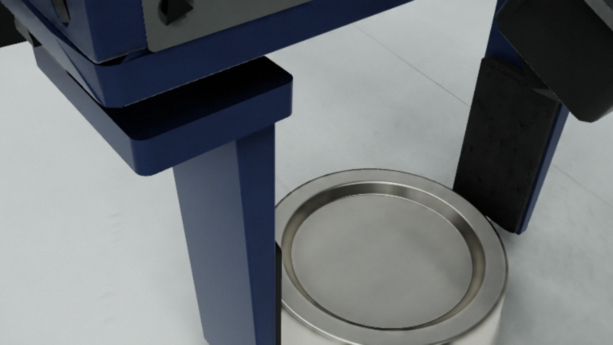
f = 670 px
Q1. distance camera the spot at <98, 262>
In centimeters, please. Digits only.
A1. 21

Q2. Distance from camera: which is greater, the spot at <399, 108> or the spot at <21, 335>?
A2. spot at <399, 108>

Q3. Along the viewing direction, how far away is the spot at <23, 201> in centimeters? Digits only.
A3. 23

Q4. The spot at <142, 124> closer than 6 centimeters to the lens?
A4. nope

Q5. farther from camera: the spot at <144, 69> or the spot at <256, 334>?
A5. spot at <256, 334>

Q6. Measure the straight-line distance from the spot at <399, 108> to the spot at <23, 201>. In centimeters, please. Digits only.
A6. 15

